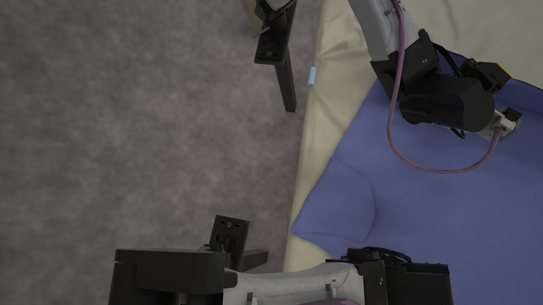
What's the camera's distance to point <379, 225>? (in mm)
~604 millimetres
Estimate the camera's range to point <150, 269>. (in mm)
~235 millimetres
Find which of point <282, 68> and point <430, 217> lies farther from the camera.
Point <282, 68>
What distance separates point <496, 186> from the camera? (in mm)
~593 millimetres
Is point <378, 214> or point <497, 79> the nearer one?
Point <497, 79>
need distance point <378, 214> to point <496, 186>
(in mm)
~242 millimetres
